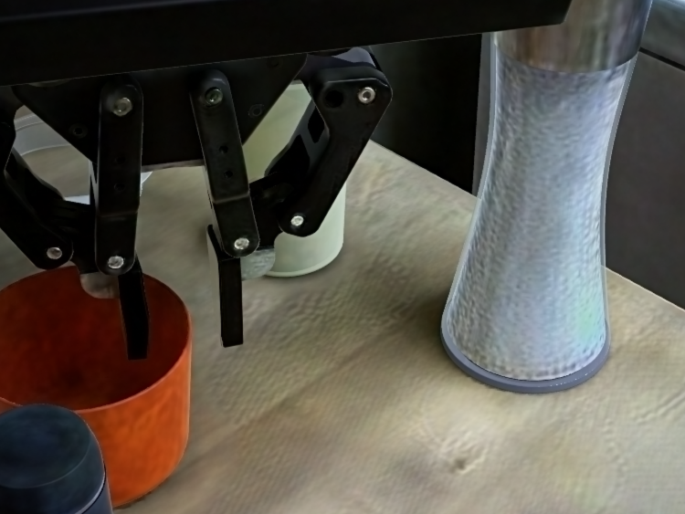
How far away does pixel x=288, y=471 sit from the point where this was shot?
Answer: 47.4 centimetres
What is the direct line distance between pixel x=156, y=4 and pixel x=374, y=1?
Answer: 4.6 centimetres
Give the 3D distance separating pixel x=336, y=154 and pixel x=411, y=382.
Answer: 11.6 centimetres
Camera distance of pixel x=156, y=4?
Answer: 28.6 centimetres
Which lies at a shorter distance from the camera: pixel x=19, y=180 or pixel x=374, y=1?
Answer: Pixel x=374, y=1
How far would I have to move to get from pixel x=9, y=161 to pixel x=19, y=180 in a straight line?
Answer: 0.9 centimetres
